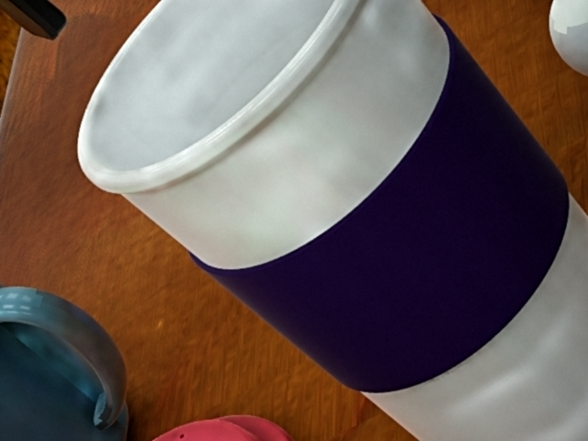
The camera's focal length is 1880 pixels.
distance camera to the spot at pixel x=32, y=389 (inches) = 24.4
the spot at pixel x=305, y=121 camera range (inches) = 16.6
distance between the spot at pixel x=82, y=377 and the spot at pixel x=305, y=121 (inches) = 9.6
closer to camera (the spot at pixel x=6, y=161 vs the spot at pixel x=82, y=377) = spot at pixel x=82, y=377
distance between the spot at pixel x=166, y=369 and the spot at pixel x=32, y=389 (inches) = 2.6
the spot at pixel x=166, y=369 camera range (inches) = 26.4
